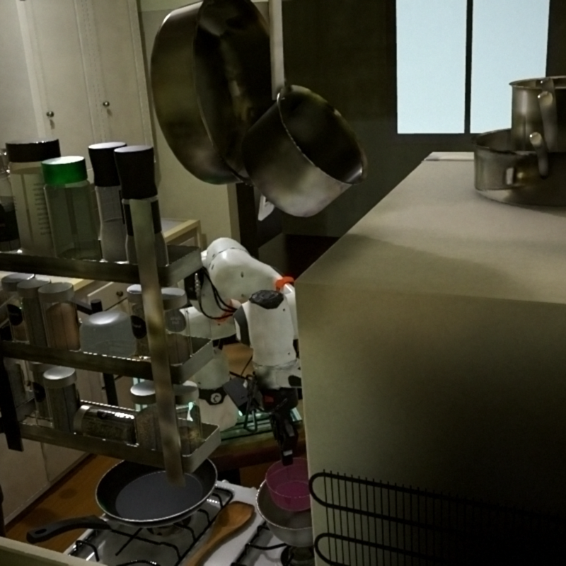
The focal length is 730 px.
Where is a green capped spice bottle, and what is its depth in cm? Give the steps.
Pixel: (63, 195)
Opposite edges: (48, 214), (93, 207)
Size in the image = sqrt((93 - 48)**2 + (214 - 207)**2) = 46 px
Actual size ~ 5.3 cm
Distance = focal length * actual size / size in the image = 730 * 5.3 / 46 = 84.1 cm
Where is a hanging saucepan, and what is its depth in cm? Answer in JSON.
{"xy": [325, 148], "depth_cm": 103.3}
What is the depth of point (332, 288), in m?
0.813
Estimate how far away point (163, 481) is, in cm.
167.1
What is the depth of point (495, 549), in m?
0.838
